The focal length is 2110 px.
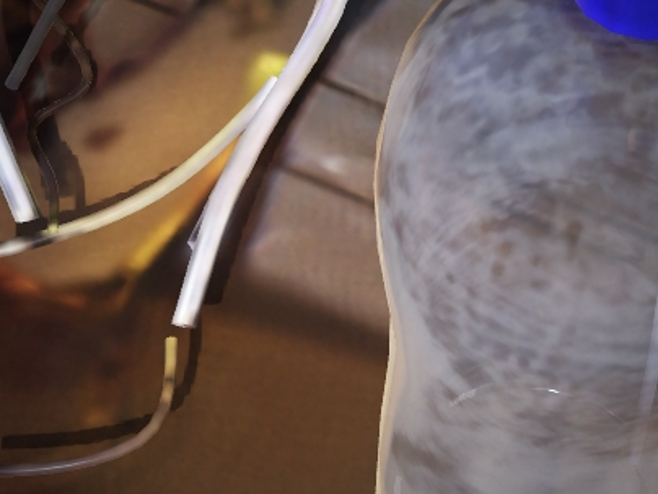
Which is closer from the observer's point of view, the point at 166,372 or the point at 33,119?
the point at 166,372

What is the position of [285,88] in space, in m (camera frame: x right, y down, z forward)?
(-0.011, -0.041, 0.548)

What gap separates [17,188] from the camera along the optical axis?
1.782 ft

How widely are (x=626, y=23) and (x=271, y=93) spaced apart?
0.853 ft

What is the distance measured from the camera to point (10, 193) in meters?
0.544

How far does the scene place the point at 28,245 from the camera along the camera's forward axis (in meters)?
0.545

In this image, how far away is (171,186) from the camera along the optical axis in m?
0.548

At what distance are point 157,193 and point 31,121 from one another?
4.9 centimetres

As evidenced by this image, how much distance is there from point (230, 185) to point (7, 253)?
61 mm

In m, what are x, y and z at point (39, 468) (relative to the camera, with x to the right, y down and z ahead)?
(-0.070, 0.054, 0.514)

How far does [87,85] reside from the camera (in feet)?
1.921

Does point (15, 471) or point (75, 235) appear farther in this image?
point (75, 235)

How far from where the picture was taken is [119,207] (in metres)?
0.547

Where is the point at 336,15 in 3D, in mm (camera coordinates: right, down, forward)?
(2, -61, 556)

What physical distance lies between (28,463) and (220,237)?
2.94 inches

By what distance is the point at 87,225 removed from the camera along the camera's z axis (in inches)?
21.52

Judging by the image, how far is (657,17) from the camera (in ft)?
0.956

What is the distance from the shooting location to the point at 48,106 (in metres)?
0.579

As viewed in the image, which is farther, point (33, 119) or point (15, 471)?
point (33, 119)

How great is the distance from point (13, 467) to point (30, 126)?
0.341 feet

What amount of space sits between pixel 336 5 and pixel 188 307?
91 mm
